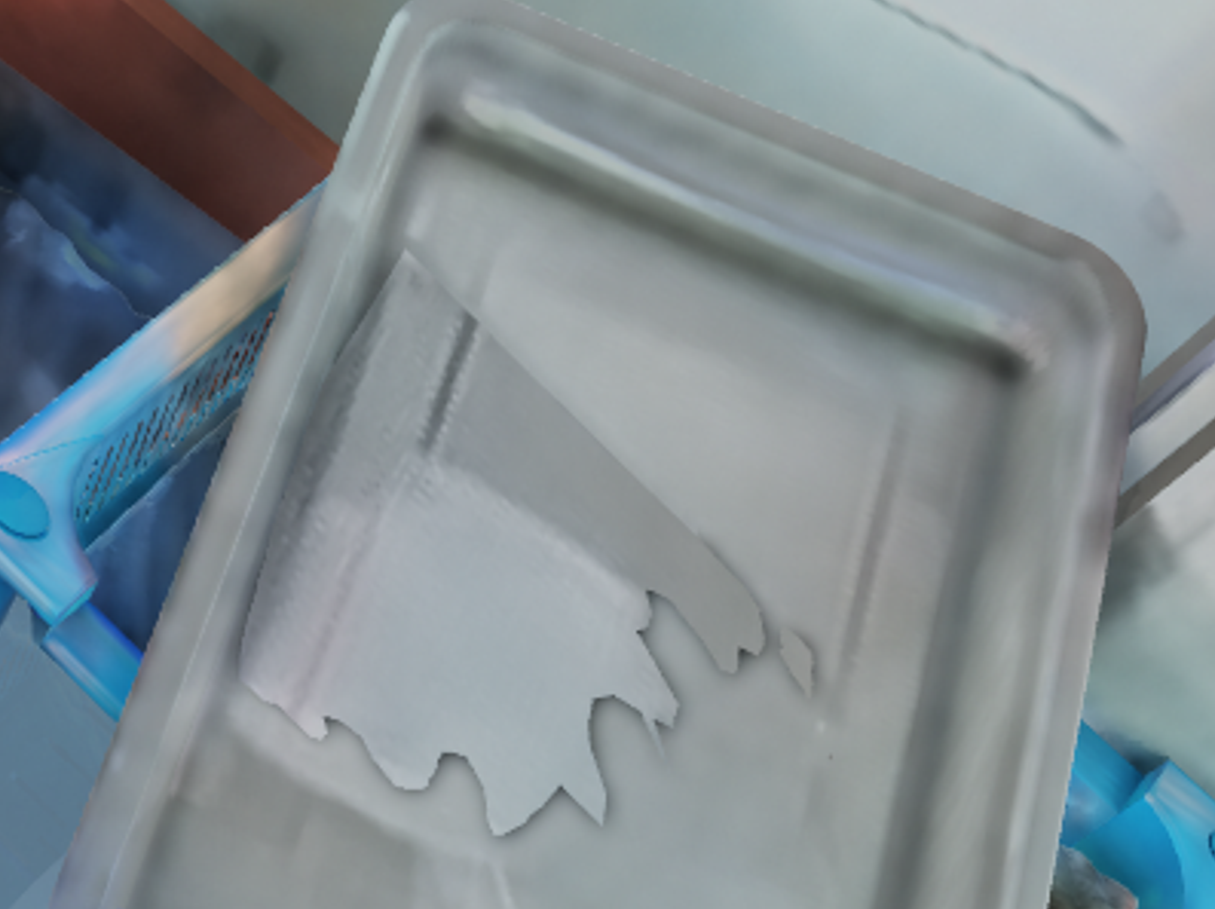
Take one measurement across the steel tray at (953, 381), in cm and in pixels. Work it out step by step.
Real span ≈ 21.3 cm
Opposite edges: (220, 455), (1068, 784)
Apparent span = √((1068 - 220)² + (784 - 455)²) = 910 px
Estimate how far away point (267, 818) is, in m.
0.610
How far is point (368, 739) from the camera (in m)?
0.625
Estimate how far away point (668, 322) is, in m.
0.700
